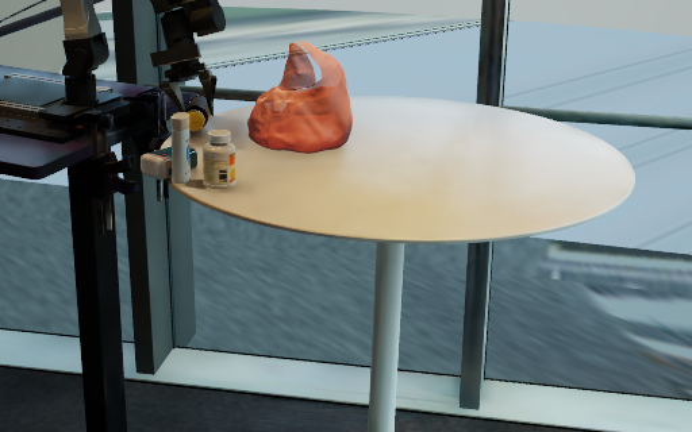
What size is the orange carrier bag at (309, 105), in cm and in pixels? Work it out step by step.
Actual size ≈ 19.7 cm
Edge pixels: (285, 150), (335, 59)
Apparent size = √((335 − 285)² + (150 − 59)²) = 104 px
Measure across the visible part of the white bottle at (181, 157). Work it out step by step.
Actual size ≈ 9.6 cm
Edge pixels: (181, 129), (181, 183)
Apparent size = 183 − 129 = 54 px
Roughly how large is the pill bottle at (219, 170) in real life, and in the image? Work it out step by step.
Actual size ≈ 7.9 cm
Edge pixels: (219, 143), (219, 188)
Apparent size = 188 − 143 = 45 px
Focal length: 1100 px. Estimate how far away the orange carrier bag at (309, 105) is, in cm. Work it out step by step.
Depth = focal length × actual size ÷ apparent size = 1100 × 19.7 ÷ 104 = 208.4 cm
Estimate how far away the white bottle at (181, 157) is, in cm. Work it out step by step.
Depth = focal length × actual size ÷ apparent size = 1100 × 9.6 ÷ 54 = 195.6 cm
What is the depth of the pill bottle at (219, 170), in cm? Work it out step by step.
Depth = focal length × actual size ÷ apparent size = 1100 × 7.9 ÷ 45 = 193.1 cm
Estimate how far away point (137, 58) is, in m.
3.029
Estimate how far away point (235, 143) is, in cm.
215.6
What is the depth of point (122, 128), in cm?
224.9
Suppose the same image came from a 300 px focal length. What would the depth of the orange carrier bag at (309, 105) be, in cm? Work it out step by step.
Depth = focal length × actual size ÷ apparent size = 300 × 19.7 ÷ 104 = 56.8 cm
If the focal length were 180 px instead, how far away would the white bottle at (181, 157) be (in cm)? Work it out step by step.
Depth = focal length × actual size ÷ apparent size = 180 × 9.6 ÷ 54 = 32.0 cm
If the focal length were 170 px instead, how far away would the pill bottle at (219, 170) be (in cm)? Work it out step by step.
Depth = focal length × actual size ÷ apparent size = 170 × 7.9 ÷ 45 = 29.8 cm
